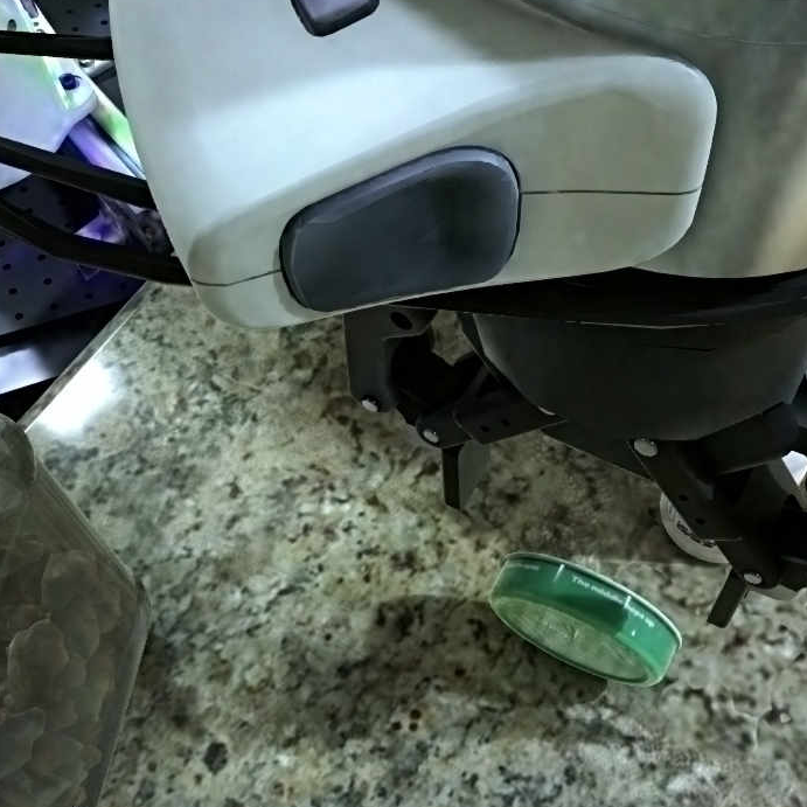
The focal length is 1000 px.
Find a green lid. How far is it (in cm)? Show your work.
Location: (547, 607)
Edge pixels: (498, 576), (670, 661)
Span in pixels = √((670 - 498)² + (661 - 576)²) = 192 px
Real span ≈ 6.8 cm
Depth = focal length × real span / span in pixels = 1000 × 6.8 / 192 = 35.4 cm
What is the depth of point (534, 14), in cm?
11.8
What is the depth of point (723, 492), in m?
0.251
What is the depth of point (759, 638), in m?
0.412
